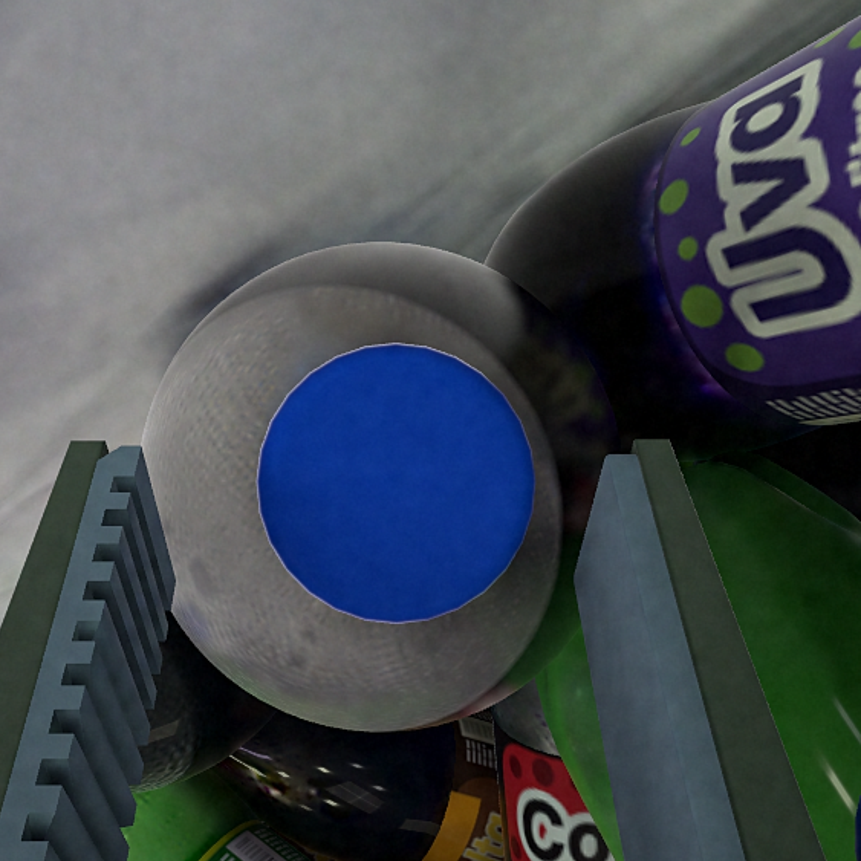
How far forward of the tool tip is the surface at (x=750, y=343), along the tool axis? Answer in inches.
3.6 inches
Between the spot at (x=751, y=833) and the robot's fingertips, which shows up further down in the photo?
the spot at (x=751, y=833)
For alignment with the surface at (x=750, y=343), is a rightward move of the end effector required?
yes
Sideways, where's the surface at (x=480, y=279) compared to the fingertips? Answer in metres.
0.019 metres to the right
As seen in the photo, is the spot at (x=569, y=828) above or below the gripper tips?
below
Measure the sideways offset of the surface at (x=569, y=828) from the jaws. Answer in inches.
3.0 inches to the right
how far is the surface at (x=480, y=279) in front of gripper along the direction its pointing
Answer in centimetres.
6.3 centimetres
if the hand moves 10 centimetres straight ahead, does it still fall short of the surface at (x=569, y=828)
no
